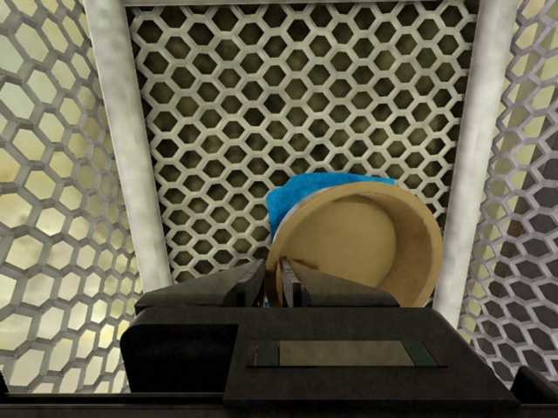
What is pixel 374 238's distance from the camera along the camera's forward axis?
0.15 metres

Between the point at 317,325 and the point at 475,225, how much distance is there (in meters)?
0.26

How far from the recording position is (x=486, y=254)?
0.28 metres

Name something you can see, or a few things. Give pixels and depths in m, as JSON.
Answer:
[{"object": "mesh container", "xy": [330, 96], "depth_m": 0.207}]

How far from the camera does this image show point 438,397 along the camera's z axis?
3.4 centimetres

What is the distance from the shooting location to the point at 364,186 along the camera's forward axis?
11.2 centimetres

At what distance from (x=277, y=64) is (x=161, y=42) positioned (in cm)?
9.3

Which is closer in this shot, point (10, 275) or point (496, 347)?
point (10, 275)

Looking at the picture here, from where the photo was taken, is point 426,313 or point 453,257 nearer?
point 426,313

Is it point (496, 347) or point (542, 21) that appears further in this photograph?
point (496, 347)

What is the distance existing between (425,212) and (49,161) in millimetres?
211

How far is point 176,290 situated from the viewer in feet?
0.20

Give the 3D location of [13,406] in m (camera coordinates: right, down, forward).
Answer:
(-0.039, 0.029, 0.035)

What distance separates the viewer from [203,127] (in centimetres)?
20.4

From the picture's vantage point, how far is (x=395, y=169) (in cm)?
25.6

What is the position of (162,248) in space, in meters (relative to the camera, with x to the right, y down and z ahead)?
(-0.106, 0.036, 0.214)

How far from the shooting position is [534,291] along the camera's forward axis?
0.19 metres

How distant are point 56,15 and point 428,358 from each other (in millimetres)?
245
